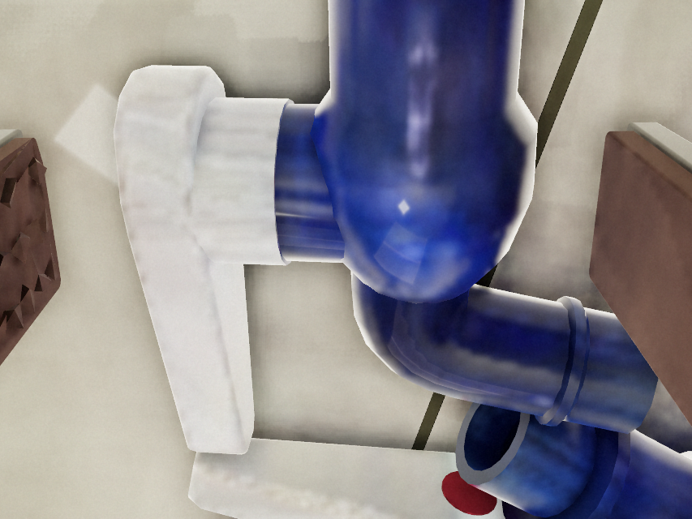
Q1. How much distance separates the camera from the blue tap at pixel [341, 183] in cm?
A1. about 9.0 cm

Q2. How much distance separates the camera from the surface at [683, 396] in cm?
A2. about 7.2 cm

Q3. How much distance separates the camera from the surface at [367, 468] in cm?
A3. about 13.7 cm

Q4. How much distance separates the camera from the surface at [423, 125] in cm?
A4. about 8.5 cm

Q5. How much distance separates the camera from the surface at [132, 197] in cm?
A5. about 9.4 cm

